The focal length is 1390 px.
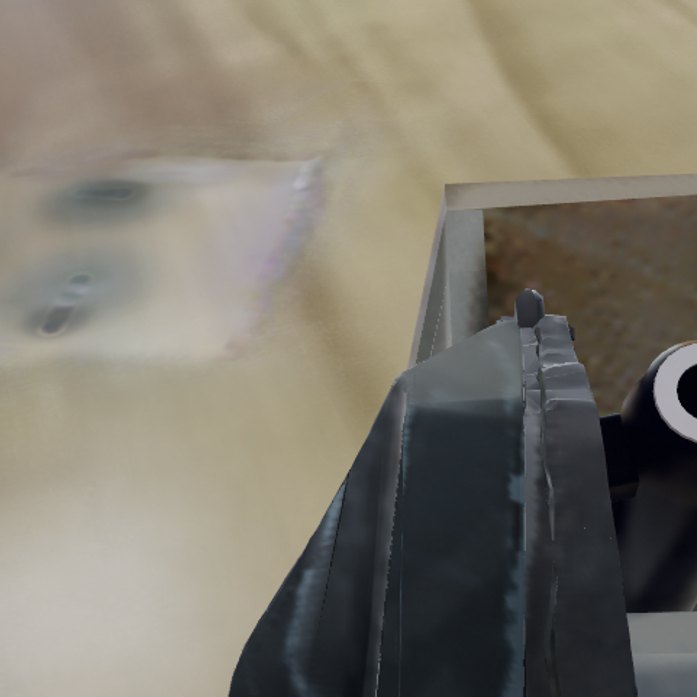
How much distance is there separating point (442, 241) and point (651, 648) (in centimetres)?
7.5

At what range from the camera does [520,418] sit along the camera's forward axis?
74 mm

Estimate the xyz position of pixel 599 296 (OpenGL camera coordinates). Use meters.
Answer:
(0.033, 0.007, -0.180)

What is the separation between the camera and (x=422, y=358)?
0.600 ft

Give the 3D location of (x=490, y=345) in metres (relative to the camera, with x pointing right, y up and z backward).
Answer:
(0.010, 0.000, -0.093)

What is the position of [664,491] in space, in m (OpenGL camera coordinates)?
(0.021, -0.010, -0.092)

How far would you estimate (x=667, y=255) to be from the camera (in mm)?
176

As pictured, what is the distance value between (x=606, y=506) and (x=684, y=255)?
0.374 feet

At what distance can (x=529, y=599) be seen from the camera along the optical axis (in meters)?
0.06

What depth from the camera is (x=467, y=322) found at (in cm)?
16.9

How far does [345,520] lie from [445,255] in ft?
0.33

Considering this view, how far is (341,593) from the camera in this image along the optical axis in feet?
0.23

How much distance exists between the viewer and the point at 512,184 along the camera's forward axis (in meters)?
0.18

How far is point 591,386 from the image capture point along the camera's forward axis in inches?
7.42

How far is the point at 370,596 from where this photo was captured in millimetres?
69
